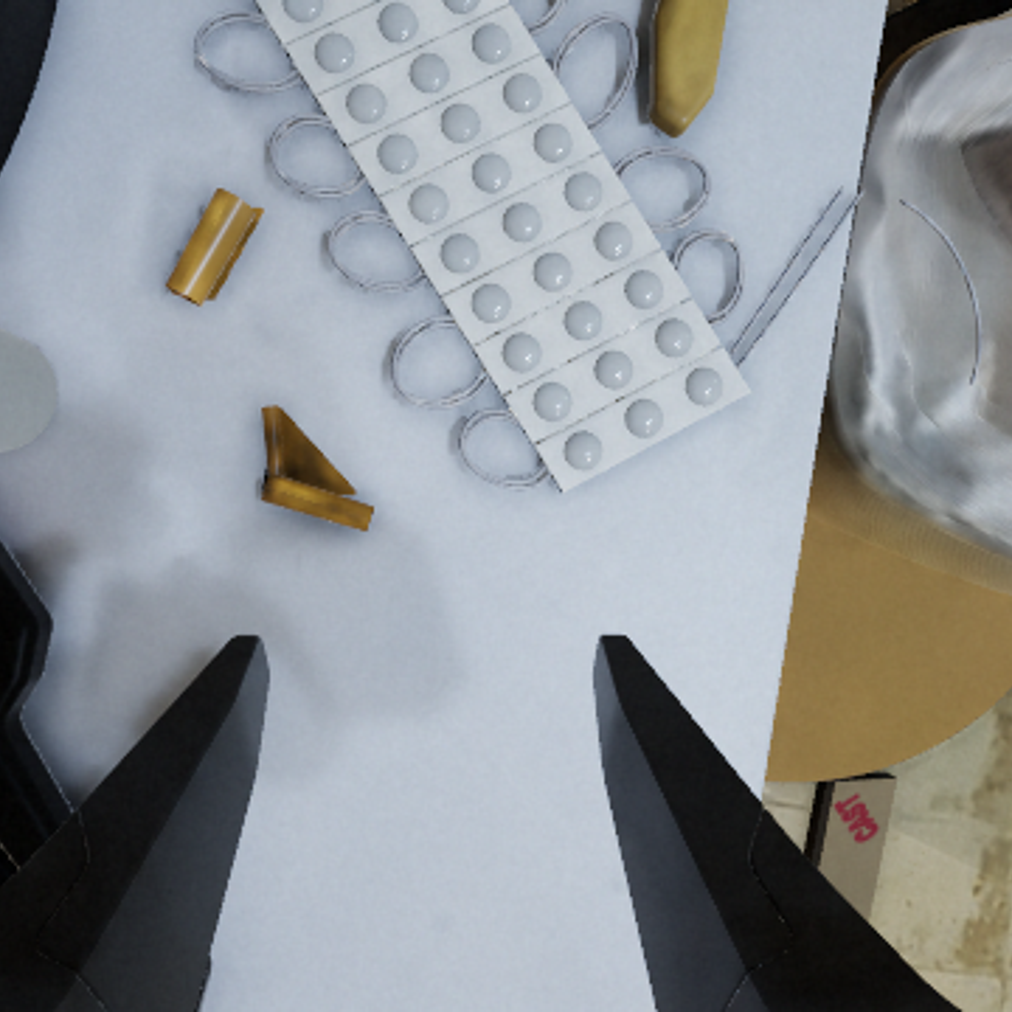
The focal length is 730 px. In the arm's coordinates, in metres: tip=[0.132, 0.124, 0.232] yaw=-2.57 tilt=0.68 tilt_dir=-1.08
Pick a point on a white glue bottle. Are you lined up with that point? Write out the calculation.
White glue bottle: at (4, 378)
Going straight down, the gripper lands at: (416, 577)
Offset right in the image ≈ -0.123 m
Offset up in the image ≈ 0.062 m
Image right, in the arm's axes = (cos(yaw), sin(yaw)) = (cos(-2.57), sin(-2.57)) = (-0.841, -0.541)
Image up, in the arm's axes = (-sin(yaw), cos(yaw)) = (0.541, -0.841)
Move = offset right * image right + offset up * image up = -0.123 * (-0.841, -0.541) + 0.062 * (0.541, -0.841) = (0.137, 0.014) m
Goal = tip + move = (0.132, 0.124) + (0.137, 0.014) = (0.269, 0.138) m
Distance to move = sqrt(0.137^2 + 0.014^2) = 0.138 m
Lined up (within 0.02 m)? 0.138 >= 0.02, so no
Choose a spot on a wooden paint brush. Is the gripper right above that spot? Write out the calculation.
Wooden paint brush: at (687, 32)
Going straight down, the gripper lands at: (416, 577)
Offset right in the image ≈ 0.093 m
Offset up in the image ≈ 0.191 m
Image right, in the arm's axes = (cos(yaw), sin(yaw)) = (cos(-2.57), sin(-2.57)) = (-0.841, -0.541)
Image up, in the arm's axes = (-sin(yaw), cos(yaw)) = (0.541, -0.841)
Move = offset right * image right + offset up * image up = 0.093 * (-0.841, -0.541) + 0.191 * (0.541, -0.841) = (0.025, -0.211) m
Goal = tip + move = (0.132, 0.124) + (0.025, -0.211) = (0.157, -0.087) m
Distance to move = sqrt(0.025^2 + (-0.211)^2) = 0.212 m
Lined up (within 0.02 m)? 0.212 >= 0.02, so no
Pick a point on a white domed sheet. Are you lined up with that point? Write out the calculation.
White domed sheet: at (535, 175)
Going straight down, the gripper lands at: (416, 577)
Offset right in the image ≈ 0.041 m
Offset up in the image ≈ 0.143 m
Image right, in the arm's axes = (cos(yaw), sin(yaw)) = (cos(-2.57), sin(-2.57)) = (-0.841, -0.541)
Image up, in the arm's axes = (-sin(yaw), cos(yaw)) = (0.541, -0.841)
Move = offset right * image right + offset up * image up = 0.041 * (-0.841, -0.541) + 0.143 * (0.541, -0.841) = (0.043, -0.142) m
Goal = tip + move = (0.132, 0.124) + (0.043, -0.142) = (0.175, -0.018) m
Distance to move = sqrt(0.043^2 + (-0.142)^2) = 0.148 m
Lined up (within 0.02 m)? 0.148 >= 0.02, so no
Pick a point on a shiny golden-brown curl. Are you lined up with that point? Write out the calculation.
Shiny golden-brown curl: at (220, 220)
Going straight down, the gripper lands at: (416, 577)
Offset right in the image ≈ -0.066 m
Offset up in the image ≈ 0.120 m
Image right, in the arm's axes = (cos(yaw), sin(yaw)) = (cos(-2.57), sin(-2.57)) = (-0.841, -0.541)
Image up, in the arm's axes = (-sin(yaw), cos(yaw)) = (0.541, -0.841)
Move = offset right * image right + offset up * image up = -0.066 * (-0.841, -0.541) + 0.120 * (0.541, -0.841) = (0.120, -0.065) m
Goal = tip + move = (0.132, 0.124) + (0.120, -0.065) = (0.252, 0.059) m
Distance to move = sqrt(0.120^2 + (-0.065)^2) = 0.136 m
Lined up (within 0.02 m)? 0.136 >= 0.02, so no
